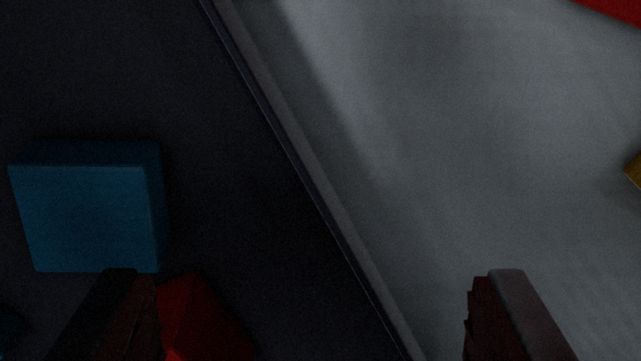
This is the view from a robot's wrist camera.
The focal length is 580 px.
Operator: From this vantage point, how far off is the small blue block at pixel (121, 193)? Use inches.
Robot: 5
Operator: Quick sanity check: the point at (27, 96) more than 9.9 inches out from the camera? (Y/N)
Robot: N.
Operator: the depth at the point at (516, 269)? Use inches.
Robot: 3
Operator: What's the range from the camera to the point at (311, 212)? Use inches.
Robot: 6
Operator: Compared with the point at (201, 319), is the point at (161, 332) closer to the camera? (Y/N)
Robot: Y.
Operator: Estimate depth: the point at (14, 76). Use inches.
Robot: 5
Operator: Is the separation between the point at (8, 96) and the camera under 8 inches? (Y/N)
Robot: Y.
